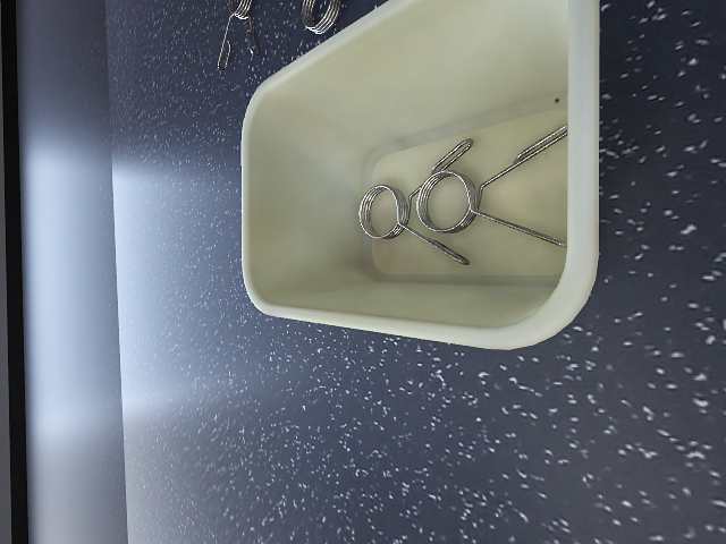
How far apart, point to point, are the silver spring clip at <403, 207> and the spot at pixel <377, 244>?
around 5.9 cm
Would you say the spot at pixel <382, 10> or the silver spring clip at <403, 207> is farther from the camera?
the silver spring clip at <403, 207>
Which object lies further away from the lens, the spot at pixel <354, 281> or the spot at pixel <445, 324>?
the spot at pixel <354, 281>
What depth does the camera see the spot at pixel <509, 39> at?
around 22.7 cm
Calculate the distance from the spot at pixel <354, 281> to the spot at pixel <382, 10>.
around 24.3 cm
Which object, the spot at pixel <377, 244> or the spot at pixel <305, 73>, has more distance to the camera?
the spot at pixel <377, 244>
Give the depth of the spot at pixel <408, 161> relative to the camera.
around 38.2 cm
